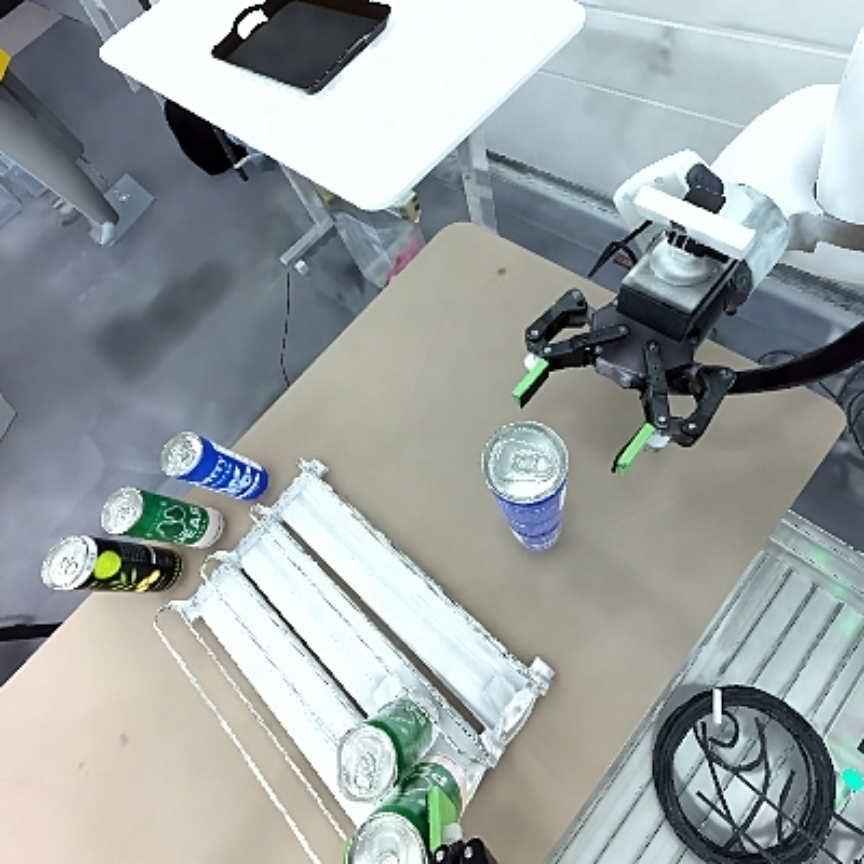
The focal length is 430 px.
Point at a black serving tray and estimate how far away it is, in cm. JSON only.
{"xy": [325, 33], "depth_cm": 100.3}
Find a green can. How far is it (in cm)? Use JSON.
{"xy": [197, 525], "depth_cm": 54.0}
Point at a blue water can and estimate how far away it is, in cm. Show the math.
Location: (513, 461)
Edge pixels: (486, 478), (568, 478)
Size in the image = 568 − 486 = 82 px
Actual size ≈ 4.9 cm
Distance from the camera = focal length × actual size / size in the image = 430 × 4.9 / 82 = 25.7 cm
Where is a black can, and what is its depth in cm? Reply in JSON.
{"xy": [132, 562], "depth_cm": 50.4}
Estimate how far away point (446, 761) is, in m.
0.36
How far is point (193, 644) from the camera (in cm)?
53.7
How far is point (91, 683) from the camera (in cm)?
54.7
